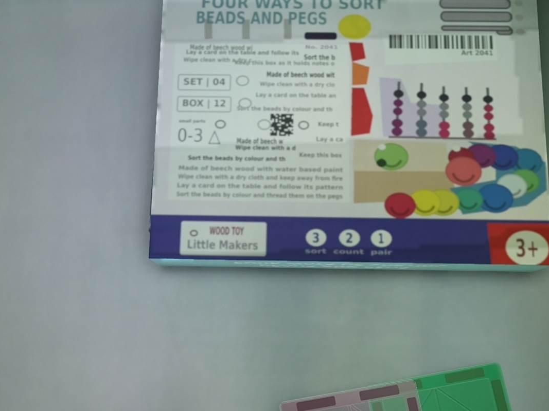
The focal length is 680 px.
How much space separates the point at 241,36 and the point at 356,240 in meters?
0.13

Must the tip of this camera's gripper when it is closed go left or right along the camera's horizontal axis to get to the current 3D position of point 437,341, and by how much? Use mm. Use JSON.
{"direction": "right", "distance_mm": 101}

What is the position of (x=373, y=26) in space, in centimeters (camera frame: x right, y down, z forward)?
(5.6, -10.2, 38.6)

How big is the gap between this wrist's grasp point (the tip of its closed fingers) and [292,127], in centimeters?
29.7

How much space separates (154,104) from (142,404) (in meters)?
0.18

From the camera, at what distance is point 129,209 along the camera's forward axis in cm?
40.0

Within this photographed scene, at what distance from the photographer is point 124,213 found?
39.9 cm

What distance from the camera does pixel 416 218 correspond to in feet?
1.19

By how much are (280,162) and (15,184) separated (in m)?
0.16

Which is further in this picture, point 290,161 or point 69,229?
point 69,229

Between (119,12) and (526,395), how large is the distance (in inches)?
13.06

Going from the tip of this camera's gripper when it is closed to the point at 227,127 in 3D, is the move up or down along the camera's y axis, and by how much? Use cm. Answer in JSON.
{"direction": "up", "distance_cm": 5.7}

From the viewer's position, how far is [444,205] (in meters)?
0.36

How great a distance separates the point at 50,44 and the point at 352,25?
188 mm

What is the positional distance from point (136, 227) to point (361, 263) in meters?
0.13

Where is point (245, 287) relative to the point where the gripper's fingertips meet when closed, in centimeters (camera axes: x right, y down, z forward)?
(-0.7, 3.4, 30.6)

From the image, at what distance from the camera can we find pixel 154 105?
41.3 cm

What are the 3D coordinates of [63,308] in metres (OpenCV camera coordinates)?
(-0.121, 0.059, 0.389)

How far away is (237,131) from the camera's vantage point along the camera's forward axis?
1.228ft

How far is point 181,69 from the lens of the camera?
0.38m

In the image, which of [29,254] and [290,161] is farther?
[29,254]

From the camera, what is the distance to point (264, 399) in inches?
14.83

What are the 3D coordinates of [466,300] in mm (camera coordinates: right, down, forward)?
(109, 54, 386)

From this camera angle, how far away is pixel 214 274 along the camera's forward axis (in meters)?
0.39
